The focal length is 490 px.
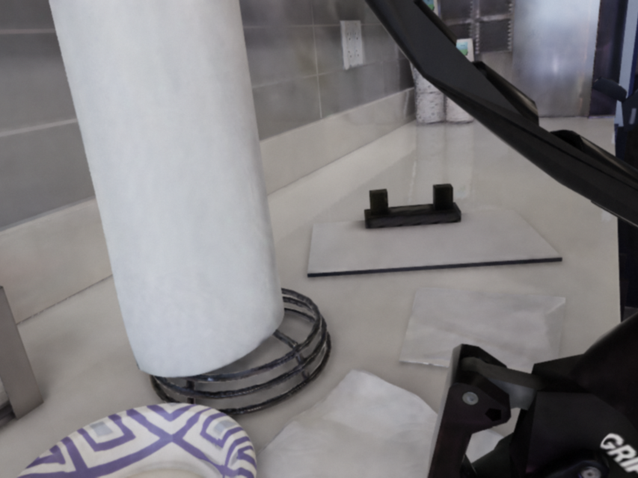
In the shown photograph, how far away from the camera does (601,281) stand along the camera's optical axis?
531mm

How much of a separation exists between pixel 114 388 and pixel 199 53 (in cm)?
29.3

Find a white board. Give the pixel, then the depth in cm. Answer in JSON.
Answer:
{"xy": [378, 248], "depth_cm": 65.5}

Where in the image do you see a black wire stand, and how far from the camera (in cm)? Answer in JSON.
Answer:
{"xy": [233, 393], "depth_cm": 37.8}

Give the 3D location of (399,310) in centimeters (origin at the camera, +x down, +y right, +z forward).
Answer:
(7.4, 8.3, 51.1)

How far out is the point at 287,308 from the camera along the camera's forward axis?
0.522 m

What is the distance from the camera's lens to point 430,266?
59.1cm

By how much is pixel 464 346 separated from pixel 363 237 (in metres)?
0.497

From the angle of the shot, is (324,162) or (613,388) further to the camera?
(324,162)

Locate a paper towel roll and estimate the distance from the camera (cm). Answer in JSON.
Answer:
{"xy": [165, 133], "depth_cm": 31.7}

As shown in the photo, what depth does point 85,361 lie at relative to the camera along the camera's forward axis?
47.5 cm

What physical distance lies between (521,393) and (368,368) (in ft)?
0.822

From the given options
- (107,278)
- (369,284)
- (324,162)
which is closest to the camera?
(369,284)

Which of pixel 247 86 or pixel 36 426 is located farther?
pixel 36 426

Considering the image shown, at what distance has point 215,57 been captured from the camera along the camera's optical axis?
1.064ft

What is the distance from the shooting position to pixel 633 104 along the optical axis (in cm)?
127.5

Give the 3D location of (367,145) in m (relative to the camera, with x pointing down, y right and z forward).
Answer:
(-0.256, 0.133, 1.349)

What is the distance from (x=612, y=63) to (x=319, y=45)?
0.845m

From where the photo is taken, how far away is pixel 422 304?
20.24 inches

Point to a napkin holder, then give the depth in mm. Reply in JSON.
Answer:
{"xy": [20, 403], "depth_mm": 401}

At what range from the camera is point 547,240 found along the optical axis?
25.30 inches
